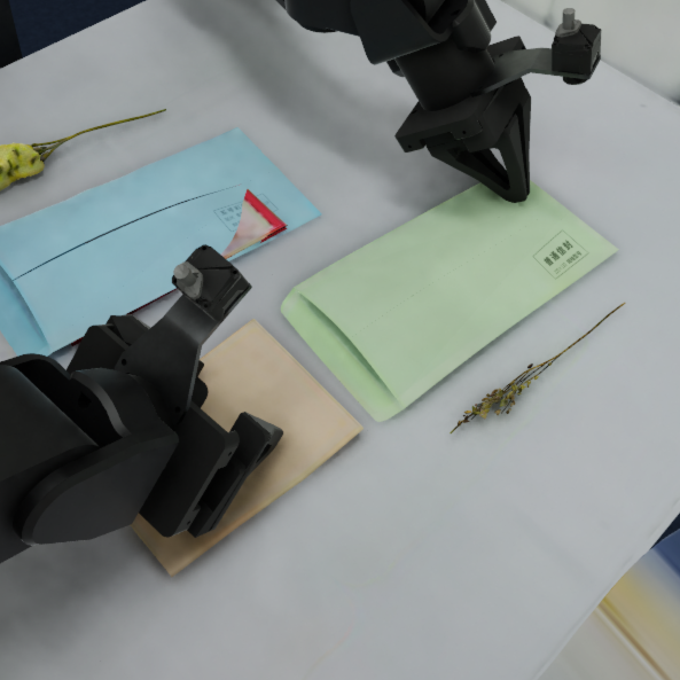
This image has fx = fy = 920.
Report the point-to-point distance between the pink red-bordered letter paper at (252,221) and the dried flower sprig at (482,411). 214 mm
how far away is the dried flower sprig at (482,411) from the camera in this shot 572 mm
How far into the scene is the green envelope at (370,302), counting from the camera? 606 mm
